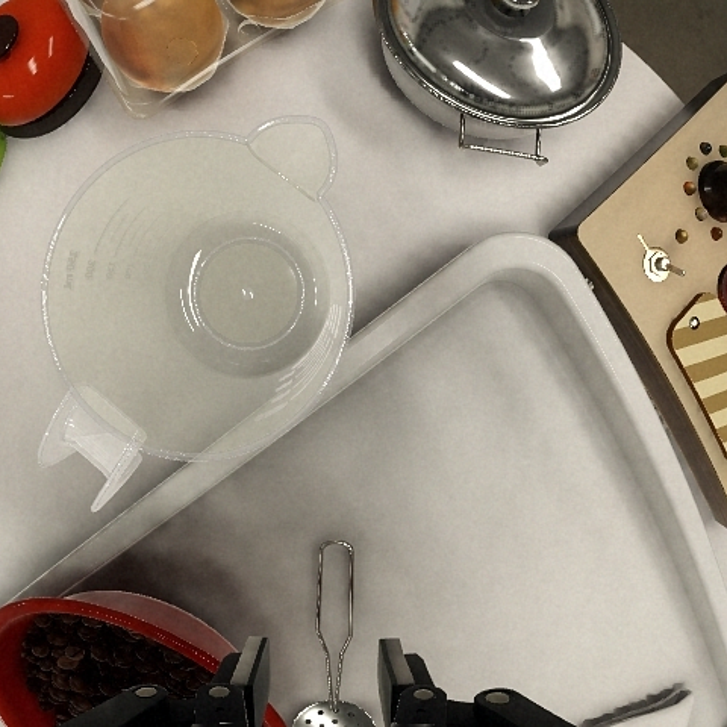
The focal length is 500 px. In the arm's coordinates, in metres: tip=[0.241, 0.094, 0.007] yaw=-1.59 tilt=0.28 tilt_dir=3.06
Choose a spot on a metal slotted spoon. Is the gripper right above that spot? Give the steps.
Metal slotted spoon: at (329, 711)
Where the gripper would land: (328, 566)
Offset right in the image: about 0.000 m
Offset up in the image: about -0.097 m
Image right, in the arm's axes = (cos(yaw), sin(yaw)) = (cos(-1.59), sin(-1.59)) = (-0.019, -1.000)
Image up, in the arm's axes = (-sin(yaw), cos(yaw)) = (1.000, -0.019)
Move = offset right * image right + offset up * image up = 0.000 * (-0.019, -1.000) + (-0.097) * (1.000, -0.019) = (-0.097, 0.002) m
New position = tip + move = (0.241, 0.094) + (-0.097, 0.002) = (0.144, 0.096) m
Distance to move = sqrt((-0.097)^2 + 0.002^2) = 0.097 m
Lined up (within 0.02 m)? 0.097 >= 0.02, so no
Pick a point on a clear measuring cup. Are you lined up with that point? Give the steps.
Clear measuring cup: at (194, 232)
Where the gripper would land: (328, 566)
Offset right in the image: about -0.053 m
Offset up in the image: about 0.146 m
Image right, in the arm's axes = (cos(yaw), sin(yaw)) = (cos(-1.59), sin(-1.59)) = (-0.019, -1.000)
Image up, in the arm's axes = (-sin(yaw), cos(yaw)) = (1.000, -0.019)
Move = offset right * image right + offset up * image up = -0.053 * (-0.019, -1.000) + 0.146 * (1.000, -0.019) = (0.147, 0.050) m
New position = tip + move = (0.241, 0.094) + (0.147, 0.050) = (0.388, 0.144) m
Distance to move = sqrt(0.147^2 + 0.050^2) = 0.155 m
Lined up (within 0.02 m)? 0.155 >= 0.02, so no
